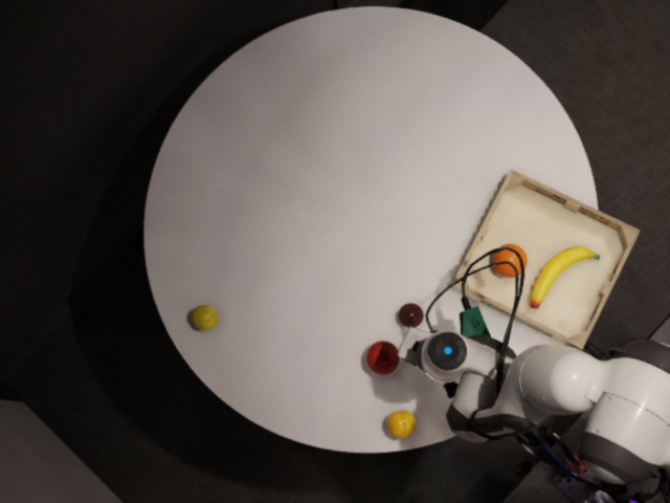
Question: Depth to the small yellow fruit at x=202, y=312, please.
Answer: The range from the camera to the small yellow fruit at x=202, y=312 is 2.21 m.

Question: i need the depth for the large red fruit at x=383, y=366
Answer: From where the picture was taken, the large red fruit at x=383, y=366 is about 2.15 m away.

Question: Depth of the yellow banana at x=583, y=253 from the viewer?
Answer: The estimated depth of the yellow banana at x=583, y=253 from the camera is 2.19 m.

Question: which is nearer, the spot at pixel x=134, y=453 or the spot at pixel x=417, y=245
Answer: Of the spot at pixel x=134, y=453 and the spot at pixel x=417, y=245, the one in front from the camera's view is the spot at pixel x=417, y=245.

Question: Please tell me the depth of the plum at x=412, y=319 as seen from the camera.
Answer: In this image, the depth of the plum at x=412, y=319 is roughly 2.18 m.

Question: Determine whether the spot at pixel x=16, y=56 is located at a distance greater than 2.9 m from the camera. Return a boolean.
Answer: False

